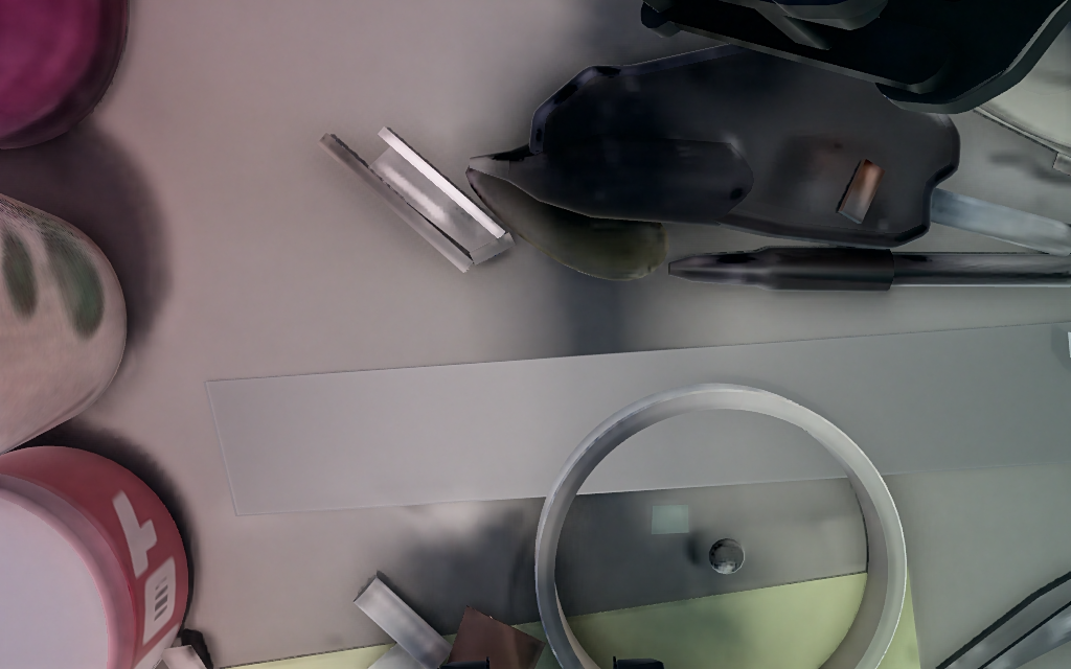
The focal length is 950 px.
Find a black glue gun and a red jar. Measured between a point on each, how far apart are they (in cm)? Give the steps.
Black glue gun: pixel (657, 159), depth ≈ 21.1 cm
Red jar: pixel (141, 522), depth ≈ 21.5 cm
Gap in the image plane ≈ 14.3 cm
Depth gap = 21.5 - 21.1 = 0.4 cm
Distance = √(gap in the image plane² + depth gap²) = √(14.3² + 0.4²) = 14.3 cm
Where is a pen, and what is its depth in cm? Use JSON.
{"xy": [864, 268], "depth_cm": 22.2}
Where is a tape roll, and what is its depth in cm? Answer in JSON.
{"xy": [863, 631], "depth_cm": 22.7}
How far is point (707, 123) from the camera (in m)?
0.214
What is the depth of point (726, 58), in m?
0.213
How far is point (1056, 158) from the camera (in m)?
0.229
